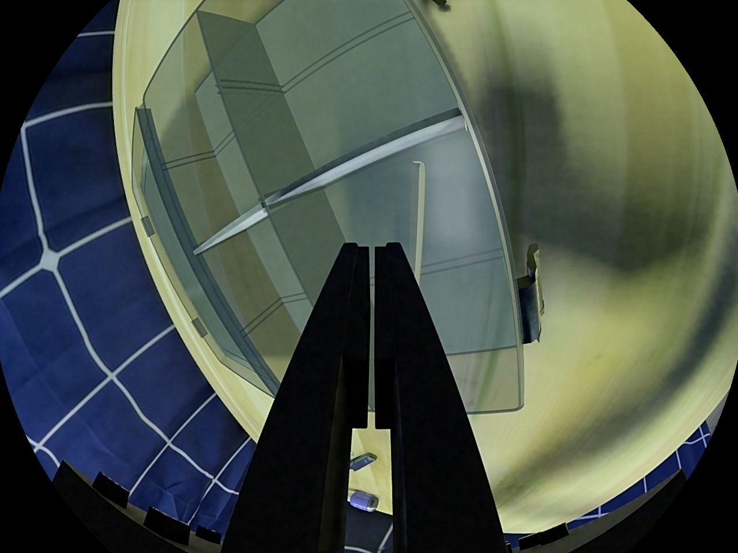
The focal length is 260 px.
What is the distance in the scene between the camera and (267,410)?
26.6 cm

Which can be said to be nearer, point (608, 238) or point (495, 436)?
point (608, 238)

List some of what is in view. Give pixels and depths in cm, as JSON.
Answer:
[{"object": "nail file", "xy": [415, 245], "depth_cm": 8.7}, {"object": "purple nail polish bottle", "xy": [355, 499], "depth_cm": 30.6}]

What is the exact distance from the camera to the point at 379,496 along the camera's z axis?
30.7 cm

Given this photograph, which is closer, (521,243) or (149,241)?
(521,243)

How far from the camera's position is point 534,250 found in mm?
73

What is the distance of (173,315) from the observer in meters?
0.264

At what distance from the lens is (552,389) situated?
0.108 meters

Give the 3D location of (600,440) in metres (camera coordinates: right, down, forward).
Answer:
(0.169, 0.120, 0.109)

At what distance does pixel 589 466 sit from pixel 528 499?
0.341ft

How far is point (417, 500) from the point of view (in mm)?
17

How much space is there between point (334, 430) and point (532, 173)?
94 mm

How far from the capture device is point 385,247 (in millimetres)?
69

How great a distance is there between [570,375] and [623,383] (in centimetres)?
4.2

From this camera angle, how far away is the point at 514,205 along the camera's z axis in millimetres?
81

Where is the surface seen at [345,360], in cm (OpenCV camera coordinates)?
(-0.3, 1.2, 3.5)

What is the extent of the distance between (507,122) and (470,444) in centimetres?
9.2

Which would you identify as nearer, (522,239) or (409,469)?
(409,469)
